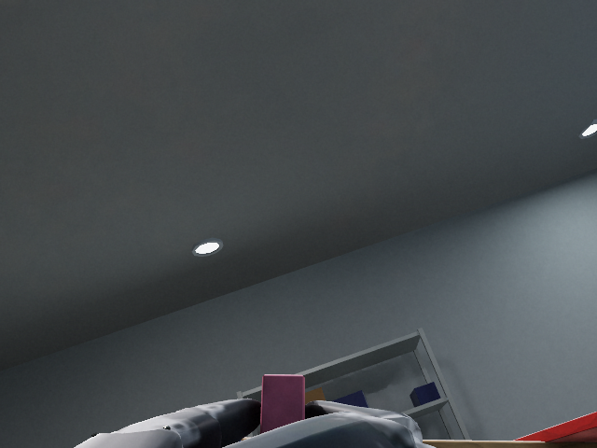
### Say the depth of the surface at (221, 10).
approximately 1.99 meters

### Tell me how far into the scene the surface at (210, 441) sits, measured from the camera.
approximately 0.17 meters

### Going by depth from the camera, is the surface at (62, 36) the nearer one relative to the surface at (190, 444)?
no

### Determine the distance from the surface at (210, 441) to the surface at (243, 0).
approximately 2.01 meters

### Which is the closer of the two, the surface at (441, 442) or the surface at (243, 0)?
the surface at (441, 442)

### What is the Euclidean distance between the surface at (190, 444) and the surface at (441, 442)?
approximately 0.10 meters

